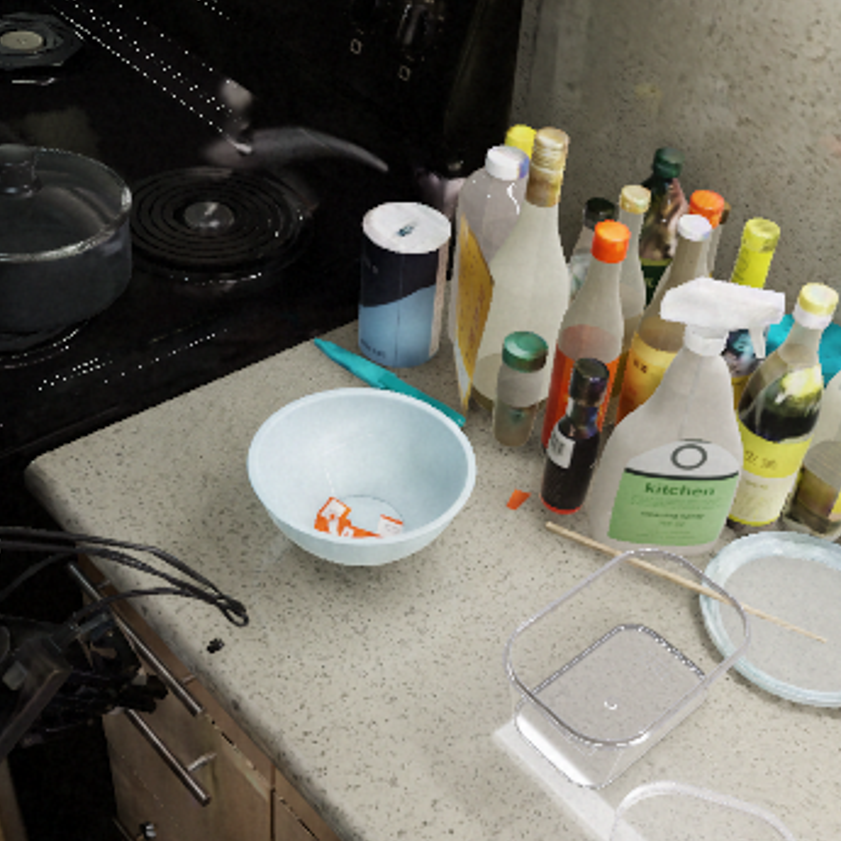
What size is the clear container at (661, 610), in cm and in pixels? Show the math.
Real span: about 19.5 cm
Edge pixels: (525, 740), (709, 577)
Span in the image = sqrt((709 - 525)^2 + (740 - 577)^2) = 246 px
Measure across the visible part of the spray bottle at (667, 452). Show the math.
Real span: about 11.5 cm
Edge pixels: (610, 436), (740, 473)
Span in the image = sqrt((740 - 610)^2 + (473 - 436)^2) = 135 px
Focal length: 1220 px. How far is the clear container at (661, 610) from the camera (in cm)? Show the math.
Distance = focal length * real span / span in the image = 1220 * 19.5 / 246 = 96.7 cm
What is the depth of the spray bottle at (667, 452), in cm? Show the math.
Distance = focal length * real span / span in the image = 1220 * 11.5 / 135 = 103.9 cm
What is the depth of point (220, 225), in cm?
126.8
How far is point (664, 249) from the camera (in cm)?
118.9
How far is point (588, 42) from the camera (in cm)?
122.5
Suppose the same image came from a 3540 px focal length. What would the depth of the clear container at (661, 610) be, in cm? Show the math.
Distance = focal length * real span / span in the image = 3540 * 19.5 / 246 = 280.6 cm
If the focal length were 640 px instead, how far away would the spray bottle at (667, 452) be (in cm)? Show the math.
Distance = focal length * real span / span in the image = 640 * 11.5 / 135 = 54.5 cm
